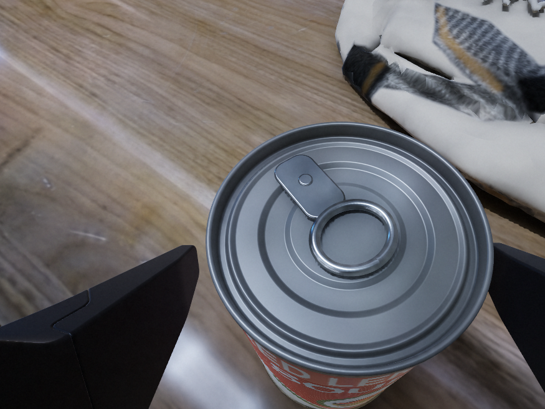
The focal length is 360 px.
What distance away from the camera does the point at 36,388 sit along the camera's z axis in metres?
0.057

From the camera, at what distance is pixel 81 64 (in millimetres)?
302

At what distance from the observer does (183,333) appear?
0.581ft

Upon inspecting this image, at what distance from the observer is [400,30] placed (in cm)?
24.4

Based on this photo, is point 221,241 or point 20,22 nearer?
point 221,241

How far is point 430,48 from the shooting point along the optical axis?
0.763ft

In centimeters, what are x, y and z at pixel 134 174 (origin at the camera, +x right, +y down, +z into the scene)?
(-8.5, -1.9, 23.4)

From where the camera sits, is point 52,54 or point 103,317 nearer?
point 103,317

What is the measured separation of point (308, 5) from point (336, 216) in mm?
298

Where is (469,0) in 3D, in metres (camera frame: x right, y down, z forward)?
(0.146, -0.151, 0.257)

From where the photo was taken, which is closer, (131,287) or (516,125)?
(131,287)

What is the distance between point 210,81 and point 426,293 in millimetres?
242

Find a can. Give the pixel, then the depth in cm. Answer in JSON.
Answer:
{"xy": [350, 226], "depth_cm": 8.9}

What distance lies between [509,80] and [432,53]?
0.177 feet

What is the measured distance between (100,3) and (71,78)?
11.0 cm

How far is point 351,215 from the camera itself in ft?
0.299

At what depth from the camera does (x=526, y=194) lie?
17.1 cm

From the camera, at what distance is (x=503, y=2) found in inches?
9.42
